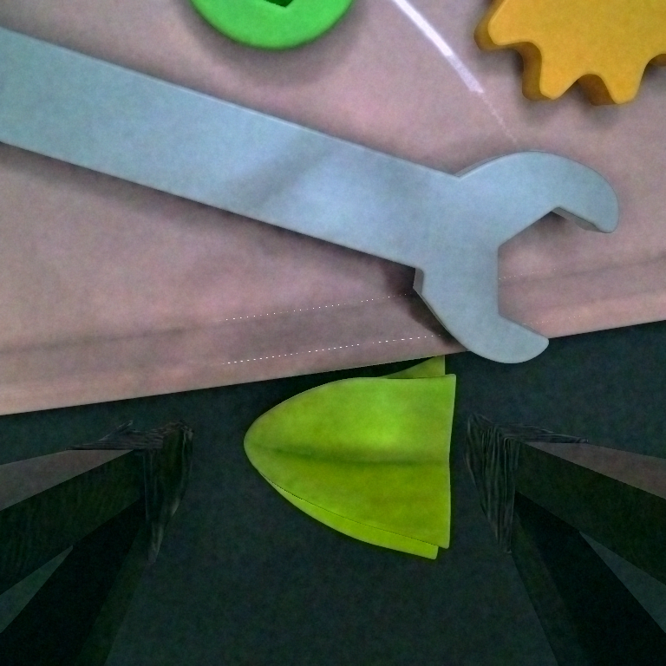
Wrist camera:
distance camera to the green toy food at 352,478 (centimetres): 11.5
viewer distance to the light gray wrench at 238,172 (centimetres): 10.5
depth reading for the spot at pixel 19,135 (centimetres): 10.1
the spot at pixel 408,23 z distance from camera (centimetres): 11.1
